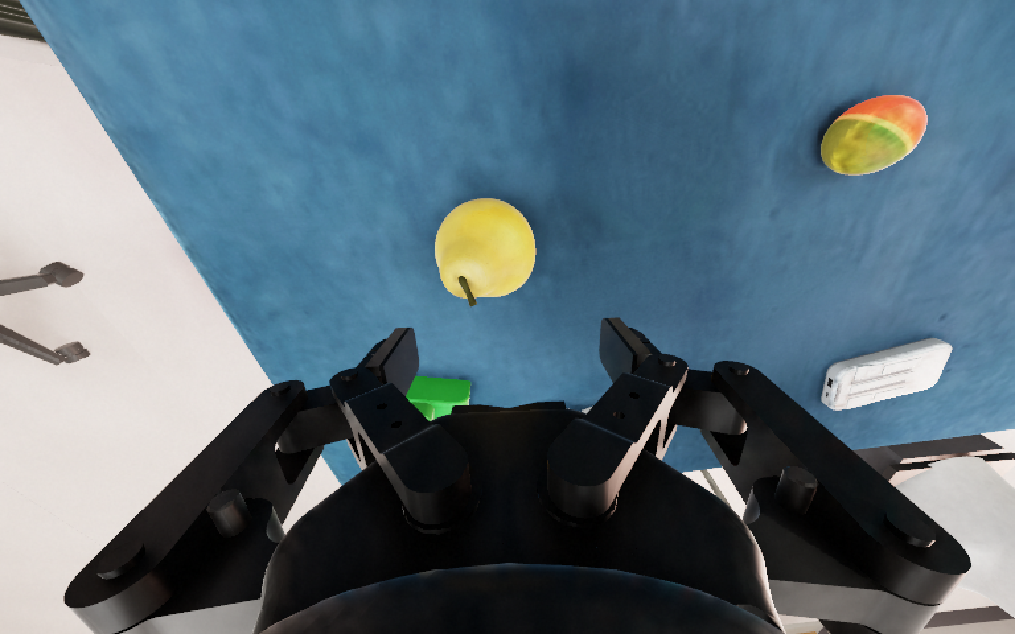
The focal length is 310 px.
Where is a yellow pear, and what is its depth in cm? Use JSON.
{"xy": [483, 267], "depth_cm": 18.8}
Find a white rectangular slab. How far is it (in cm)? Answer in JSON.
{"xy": [858, 378], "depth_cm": 33.8}
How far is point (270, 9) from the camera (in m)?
0.191
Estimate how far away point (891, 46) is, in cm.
21.1
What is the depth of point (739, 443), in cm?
9.2
